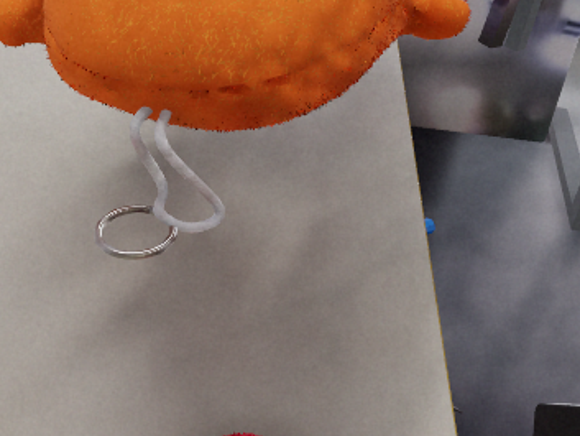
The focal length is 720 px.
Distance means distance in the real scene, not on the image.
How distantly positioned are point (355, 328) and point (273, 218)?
0.192 ft

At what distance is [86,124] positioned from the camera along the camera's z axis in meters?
0.31

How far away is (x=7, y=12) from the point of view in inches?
6.47

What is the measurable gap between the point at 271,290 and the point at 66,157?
0.11 meters

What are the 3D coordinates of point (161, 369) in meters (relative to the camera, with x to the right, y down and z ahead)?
(-0.036, 0.043, 0.202)

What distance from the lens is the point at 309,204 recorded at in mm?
271

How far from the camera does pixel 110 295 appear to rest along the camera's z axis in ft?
0.73

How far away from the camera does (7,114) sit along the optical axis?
0.31 meters

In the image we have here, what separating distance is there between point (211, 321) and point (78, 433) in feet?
0.17

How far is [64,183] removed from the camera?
27.1 centimetres

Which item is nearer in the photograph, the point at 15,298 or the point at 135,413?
the point at 135,413

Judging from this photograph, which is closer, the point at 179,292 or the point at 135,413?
the point at 135,413

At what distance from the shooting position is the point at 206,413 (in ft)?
0.63

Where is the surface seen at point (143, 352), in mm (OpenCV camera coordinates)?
(-43, 39, 206)

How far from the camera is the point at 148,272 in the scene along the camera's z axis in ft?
0.77

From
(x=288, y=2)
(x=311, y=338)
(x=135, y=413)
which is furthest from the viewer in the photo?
(x=311, y=338)

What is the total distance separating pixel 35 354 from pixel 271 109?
0.381 ft
